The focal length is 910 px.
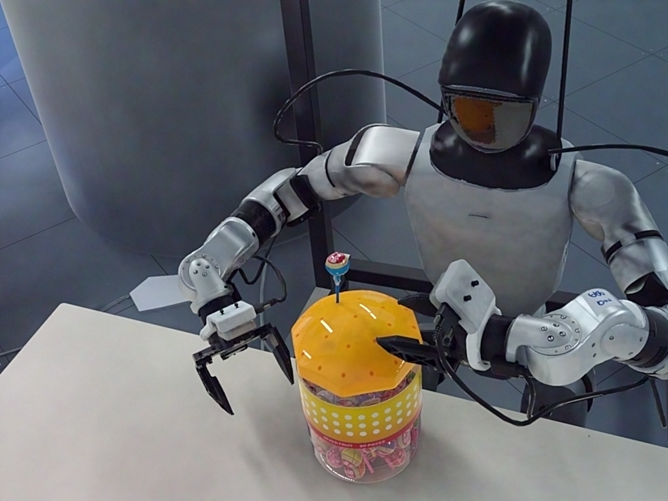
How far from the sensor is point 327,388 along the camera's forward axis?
3.293 ft

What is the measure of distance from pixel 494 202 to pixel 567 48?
193 mm

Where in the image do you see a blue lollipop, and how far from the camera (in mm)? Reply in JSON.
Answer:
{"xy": [338, 263], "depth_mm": 993}

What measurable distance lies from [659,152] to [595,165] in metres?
0.08

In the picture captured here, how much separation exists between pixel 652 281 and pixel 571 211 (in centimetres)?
13.6

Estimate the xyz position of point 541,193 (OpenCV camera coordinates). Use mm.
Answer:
(241, -66, 1060)

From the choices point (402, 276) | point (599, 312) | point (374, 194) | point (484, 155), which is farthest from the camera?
point (402, 276)

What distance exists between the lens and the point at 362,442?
105.2 centimetres

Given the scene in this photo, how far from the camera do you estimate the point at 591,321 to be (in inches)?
33.50

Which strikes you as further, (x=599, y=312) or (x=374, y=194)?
(x=374, y=194)

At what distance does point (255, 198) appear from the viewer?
1.25m

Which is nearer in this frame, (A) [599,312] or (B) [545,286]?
(A) [599,312]

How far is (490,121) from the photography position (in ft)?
3.26

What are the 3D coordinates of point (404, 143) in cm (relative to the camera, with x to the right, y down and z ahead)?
(8.7, -13.2, 112.5)

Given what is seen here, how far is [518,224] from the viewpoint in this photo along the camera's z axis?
42.54 inches

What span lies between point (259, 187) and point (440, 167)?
11.49 inches

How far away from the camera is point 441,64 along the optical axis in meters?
0.97

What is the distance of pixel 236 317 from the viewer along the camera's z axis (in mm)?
1098
